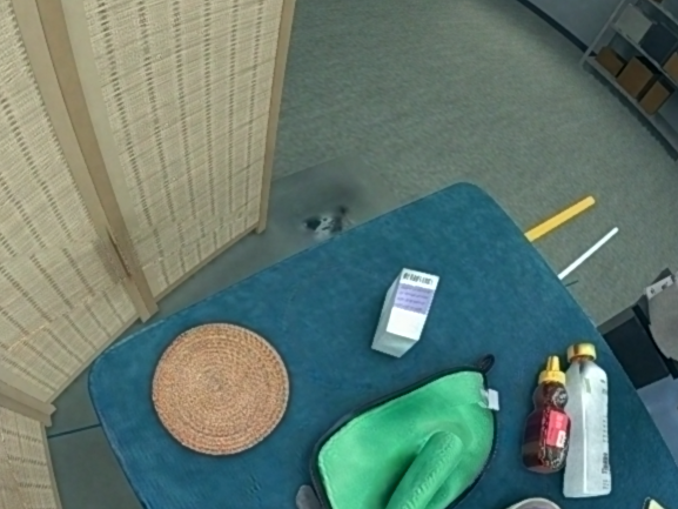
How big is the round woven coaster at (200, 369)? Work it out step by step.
Real span ≈ 15.6 cm
Edges: (172, 435), (266, 341)
Span in the image = √((266 - 172)² + (435 - 341)²) = 133 px
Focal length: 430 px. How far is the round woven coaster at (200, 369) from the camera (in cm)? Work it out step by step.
Depth = focal length × real span / span in the image = 430 × 15.6 / 133 = 50.4 cm
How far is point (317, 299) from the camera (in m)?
0.55
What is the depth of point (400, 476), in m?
0.46
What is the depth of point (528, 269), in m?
0.64
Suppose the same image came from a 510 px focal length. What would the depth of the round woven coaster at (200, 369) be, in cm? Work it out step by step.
Depth = focal length × real span / span in the image = 510 × 15.6 / 133 = 59.8 cm
